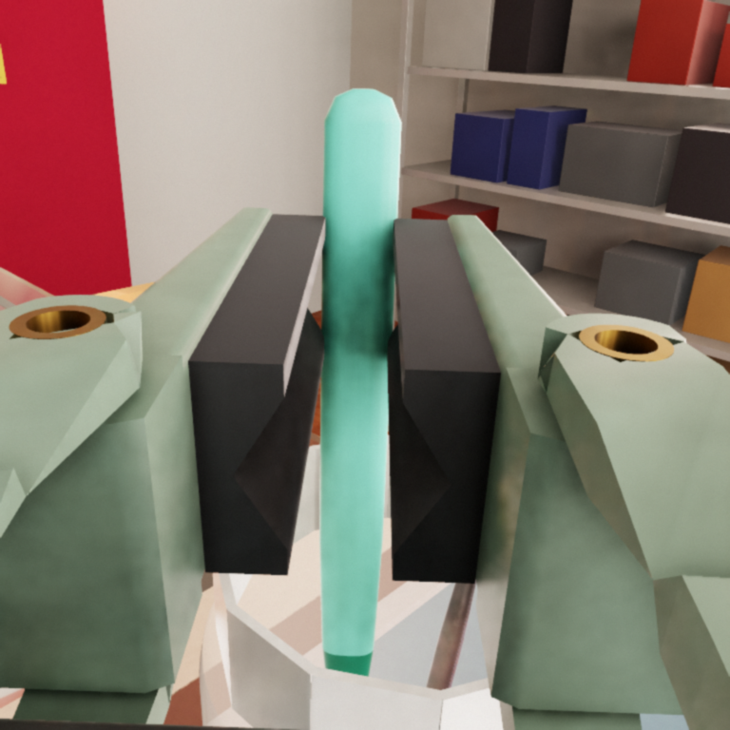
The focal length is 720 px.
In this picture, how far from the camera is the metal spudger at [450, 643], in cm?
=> 14.0 cm.
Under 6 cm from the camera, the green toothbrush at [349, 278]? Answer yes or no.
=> No.
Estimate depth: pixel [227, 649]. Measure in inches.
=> 3.9 in.
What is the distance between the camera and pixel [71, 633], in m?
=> 0.052 m.
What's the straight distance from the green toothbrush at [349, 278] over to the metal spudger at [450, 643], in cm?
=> 7.9 cm.
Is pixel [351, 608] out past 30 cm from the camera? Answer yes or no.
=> No.
